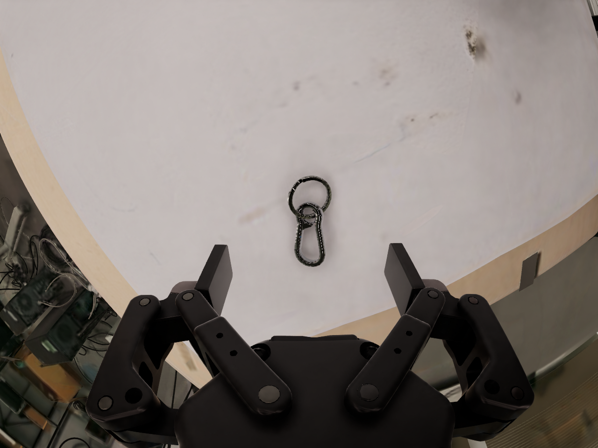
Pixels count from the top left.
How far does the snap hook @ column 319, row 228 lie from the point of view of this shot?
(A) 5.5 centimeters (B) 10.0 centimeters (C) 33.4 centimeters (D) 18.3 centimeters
D
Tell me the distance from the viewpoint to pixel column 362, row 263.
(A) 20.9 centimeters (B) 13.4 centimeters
A
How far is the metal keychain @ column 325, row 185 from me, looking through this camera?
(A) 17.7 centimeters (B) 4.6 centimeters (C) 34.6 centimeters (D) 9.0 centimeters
A
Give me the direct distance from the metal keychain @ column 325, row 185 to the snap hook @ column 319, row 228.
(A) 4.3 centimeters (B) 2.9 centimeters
B
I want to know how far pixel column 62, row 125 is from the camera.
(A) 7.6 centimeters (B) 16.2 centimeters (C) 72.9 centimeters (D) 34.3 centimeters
B
